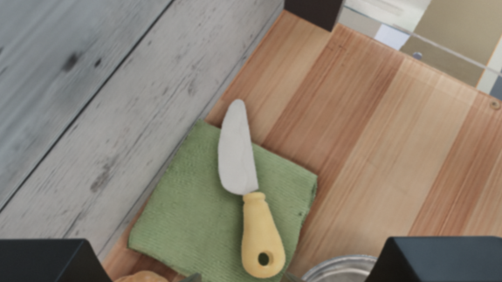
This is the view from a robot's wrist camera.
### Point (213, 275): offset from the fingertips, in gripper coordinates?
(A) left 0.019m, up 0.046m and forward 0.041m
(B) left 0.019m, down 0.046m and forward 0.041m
(B)

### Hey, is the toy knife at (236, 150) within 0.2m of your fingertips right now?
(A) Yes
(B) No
(A)

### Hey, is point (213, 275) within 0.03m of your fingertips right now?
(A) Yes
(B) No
(B)

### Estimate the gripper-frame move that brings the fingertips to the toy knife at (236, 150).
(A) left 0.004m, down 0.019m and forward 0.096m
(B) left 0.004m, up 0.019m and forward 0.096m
(B)

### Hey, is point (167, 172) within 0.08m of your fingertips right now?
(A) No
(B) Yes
(A)

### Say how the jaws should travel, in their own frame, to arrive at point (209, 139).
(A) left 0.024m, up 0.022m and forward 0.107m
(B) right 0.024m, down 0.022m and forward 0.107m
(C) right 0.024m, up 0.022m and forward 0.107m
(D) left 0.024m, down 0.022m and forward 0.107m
(A)

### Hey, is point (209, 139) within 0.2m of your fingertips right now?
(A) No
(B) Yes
(B)

